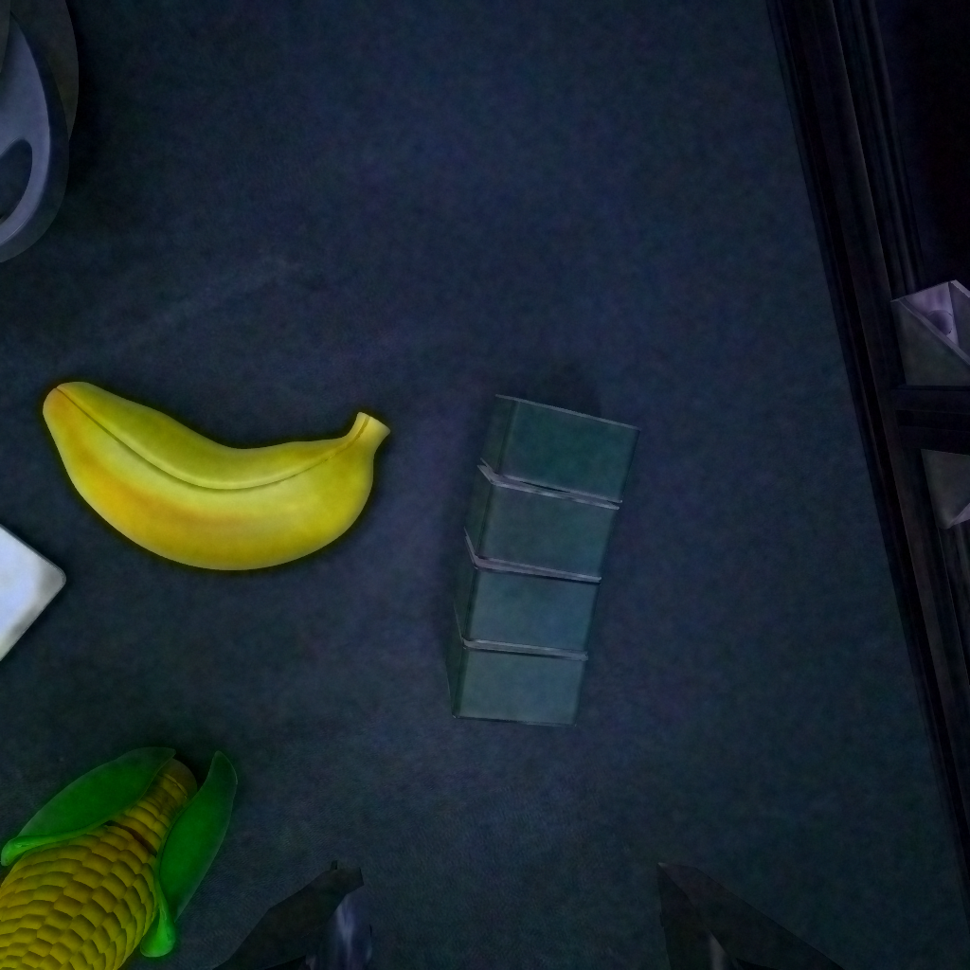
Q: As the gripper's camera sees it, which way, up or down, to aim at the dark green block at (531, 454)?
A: up
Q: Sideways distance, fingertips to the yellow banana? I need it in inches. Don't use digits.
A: left by three inches
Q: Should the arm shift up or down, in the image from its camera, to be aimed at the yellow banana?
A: up
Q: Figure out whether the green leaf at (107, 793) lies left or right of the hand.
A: left
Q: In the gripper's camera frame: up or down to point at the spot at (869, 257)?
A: up
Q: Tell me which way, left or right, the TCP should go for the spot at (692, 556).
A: right
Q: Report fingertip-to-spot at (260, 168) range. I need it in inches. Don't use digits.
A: eight inches
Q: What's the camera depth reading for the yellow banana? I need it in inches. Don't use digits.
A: seven inches
